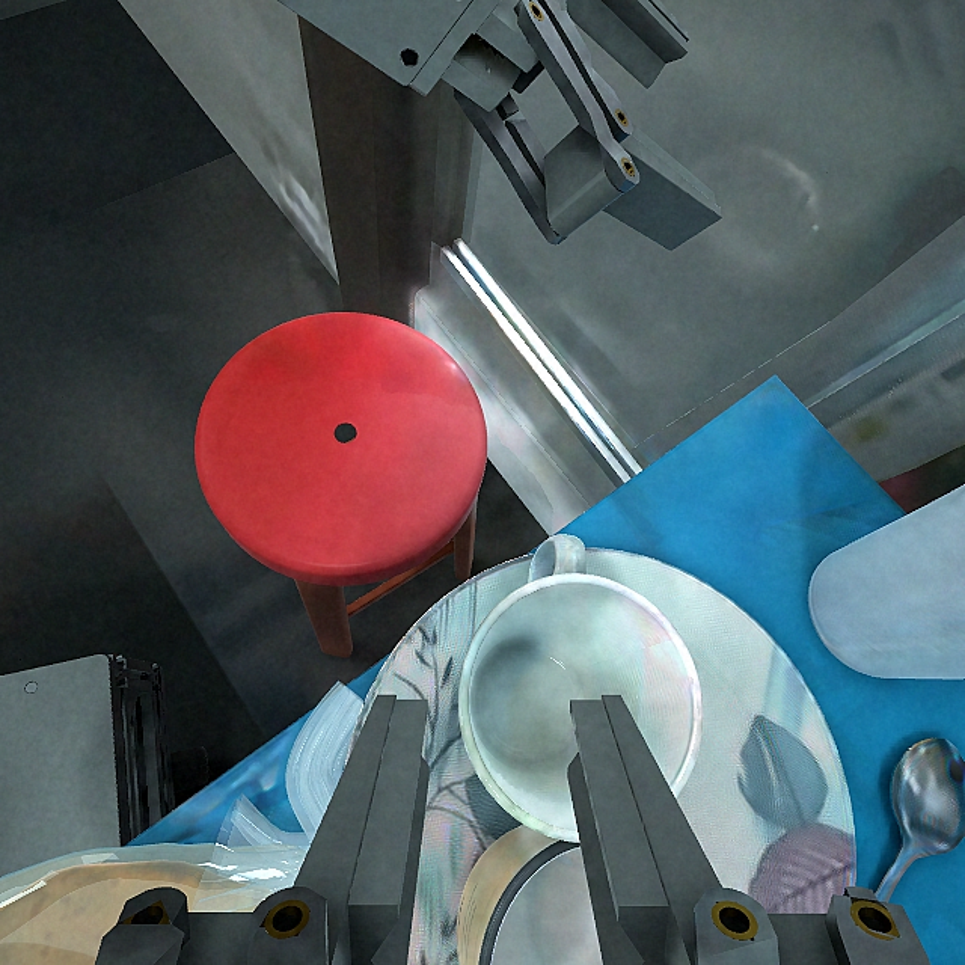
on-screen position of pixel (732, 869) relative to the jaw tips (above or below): Below
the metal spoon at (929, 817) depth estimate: 31.3 cm
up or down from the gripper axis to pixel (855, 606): Down
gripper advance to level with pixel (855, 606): 14.8 cm
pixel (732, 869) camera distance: 29.2 cm
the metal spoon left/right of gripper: Right
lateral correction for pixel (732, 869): Right: 11.0 cm
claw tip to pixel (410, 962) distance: 17.2 cm
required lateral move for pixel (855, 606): Right
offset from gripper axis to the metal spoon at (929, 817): Right: 21.5 cm; down: 13.8 cm
